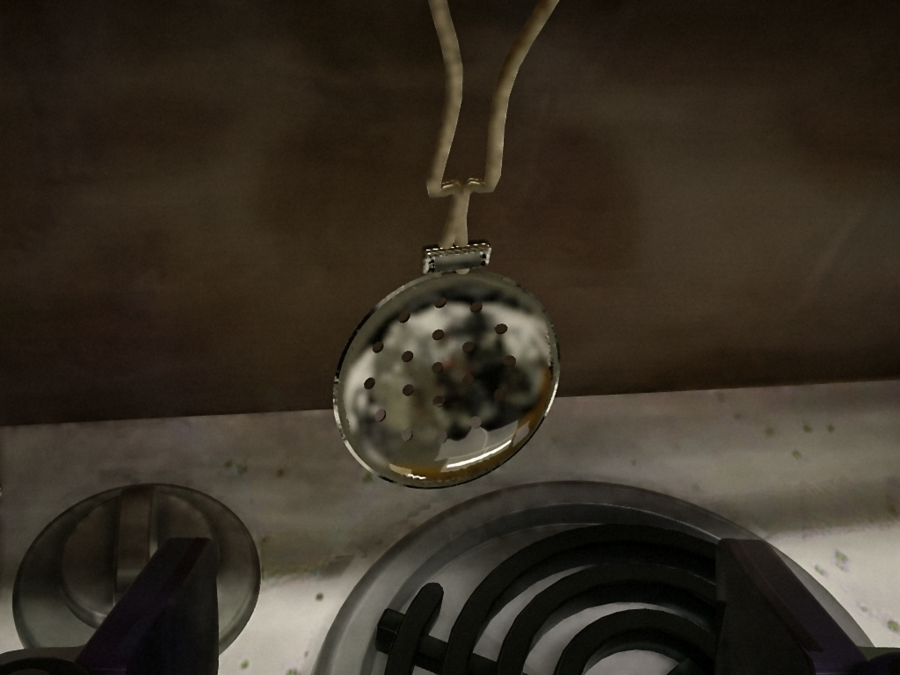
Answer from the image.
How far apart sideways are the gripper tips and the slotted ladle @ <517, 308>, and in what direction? 1.1cm right
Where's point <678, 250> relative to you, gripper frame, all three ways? 5.7cm right, 4.1cm up, 12.3cm forward
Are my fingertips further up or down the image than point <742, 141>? down
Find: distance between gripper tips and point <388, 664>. 7.2cm
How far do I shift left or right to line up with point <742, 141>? 6.8cm right
